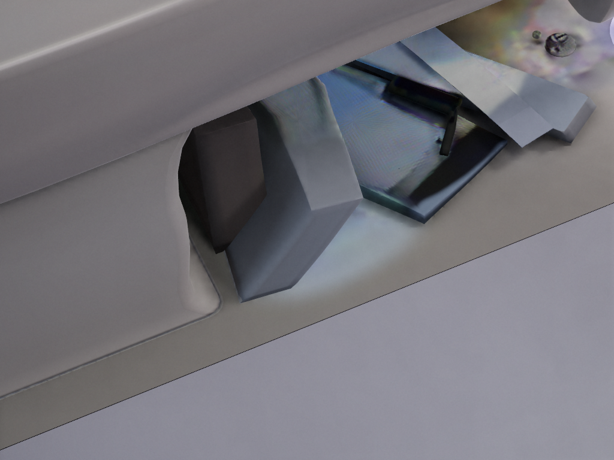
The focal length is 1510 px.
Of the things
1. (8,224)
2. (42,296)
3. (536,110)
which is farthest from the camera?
(536,110)

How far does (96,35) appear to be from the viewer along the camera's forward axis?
0.57 metres

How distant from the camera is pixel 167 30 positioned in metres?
0.59

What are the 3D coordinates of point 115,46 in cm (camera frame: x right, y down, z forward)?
(-7.4, -7.1, 58.0)

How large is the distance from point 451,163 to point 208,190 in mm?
139

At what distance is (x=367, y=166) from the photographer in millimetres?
792

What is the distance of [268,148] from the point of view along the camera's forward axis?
2.482ft

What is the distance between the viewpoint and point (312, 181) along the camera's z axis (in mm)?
731

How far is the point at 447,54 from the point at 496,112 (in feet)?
0.16

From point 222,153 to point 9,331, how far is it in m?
0.13

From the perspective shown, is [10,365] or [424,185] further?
[424,185]

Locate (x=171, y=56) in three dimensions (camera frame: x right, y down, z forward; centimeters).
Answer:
(-5.4, -6.9, 59.7)

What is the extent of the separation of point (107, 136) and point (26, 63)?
0.06m

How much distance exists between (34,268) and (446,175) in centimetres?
23.3

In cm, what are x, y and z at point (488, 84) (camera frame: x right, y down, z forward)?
(9.8, -7.9, 81.4)

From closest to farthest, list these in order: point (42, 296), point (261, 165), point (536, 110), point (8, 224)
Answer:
point (8, 224) < point (42, 296) < point (261, 165) < point (536, 110)

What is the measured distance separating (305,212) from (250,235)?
4.7 cm

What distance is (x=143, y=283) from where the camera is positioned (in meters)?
0.71

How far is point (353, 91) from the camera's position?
0.83m

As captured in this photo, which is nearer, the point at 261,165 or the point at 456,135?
the point at 261,165

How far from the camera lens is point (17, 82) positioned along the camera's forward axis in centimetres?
57.1

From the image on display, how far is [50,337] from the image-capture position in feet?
2.34
